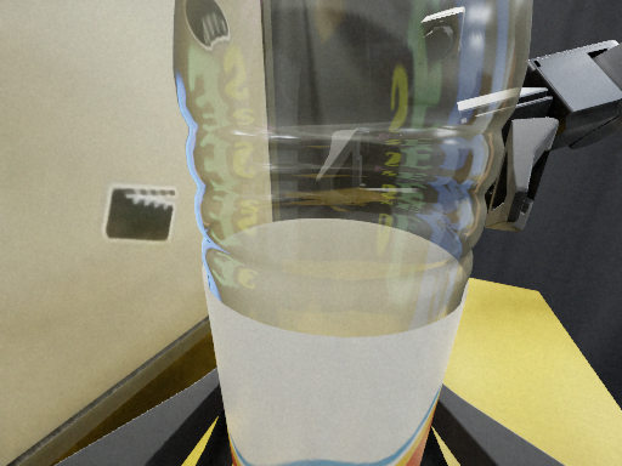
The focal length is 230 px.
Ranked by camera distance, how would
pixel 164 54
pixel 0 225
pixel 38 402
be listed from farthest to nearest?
pixel 164 54, pixel 38 402, pixel 0 225

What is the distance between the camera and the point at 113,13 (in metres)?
0.141

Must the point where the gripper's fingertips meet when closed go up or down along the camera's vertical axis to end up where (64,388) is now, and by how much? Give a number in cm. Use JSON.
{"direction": "down", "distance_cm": 4.4}

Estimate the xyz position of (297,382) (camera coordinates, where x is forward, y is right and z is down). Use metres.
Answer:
(0.036, -0.002, 0.024)

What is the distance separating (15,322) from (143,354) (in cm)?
8.6

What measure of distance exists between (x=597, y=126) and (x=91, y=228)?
0.544 m

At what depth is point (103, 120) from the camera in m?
0.144

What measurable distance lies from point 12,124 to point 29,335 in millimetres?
112

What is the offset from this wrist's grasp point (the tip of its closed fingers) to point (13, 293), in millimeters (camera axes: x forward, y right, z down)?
(21, -161, -23)

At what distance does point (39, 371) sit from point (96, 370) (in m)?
0.031

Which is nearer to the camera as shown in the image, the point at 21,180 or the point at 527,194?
the point at 21,180

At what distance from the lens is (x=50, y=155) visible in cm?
12.5

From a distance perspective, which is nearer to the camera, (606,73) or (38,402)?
(38,402)

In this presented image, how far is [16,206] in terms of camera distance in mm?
117

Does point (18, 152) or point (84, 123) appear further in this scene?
point (84, 123)

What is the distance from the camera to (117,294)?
0.536 feet

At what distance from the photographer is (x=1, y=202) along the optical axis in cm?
11.3

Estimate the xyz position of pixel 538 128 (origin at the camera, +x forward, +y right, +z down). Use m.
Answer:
(0.120, 0.120, -0.055)

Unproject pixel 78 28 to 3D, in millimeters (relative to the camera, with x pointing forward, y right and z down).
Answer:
(128, -131, -115)

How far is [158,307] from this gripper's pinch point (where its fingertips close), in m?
0.164

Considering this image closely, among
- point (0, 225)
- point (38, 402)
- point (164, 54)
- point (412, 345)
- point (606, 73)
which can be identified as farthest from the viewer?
point (606, 73)

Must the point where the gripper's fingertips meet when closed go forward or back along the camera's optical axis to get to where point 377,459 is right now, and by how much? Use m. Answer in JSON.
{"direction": "back", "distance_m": 0.056}

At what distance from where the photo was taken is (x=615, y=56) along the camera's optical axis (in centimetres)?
28.7

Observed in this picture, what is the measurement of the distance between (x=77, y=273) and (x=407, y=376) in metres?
0.192

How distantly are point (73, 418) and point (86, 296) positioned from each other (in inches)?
3.21

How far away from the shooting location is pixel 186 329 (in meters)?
0.221

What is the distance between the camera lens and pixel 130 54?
152 mm
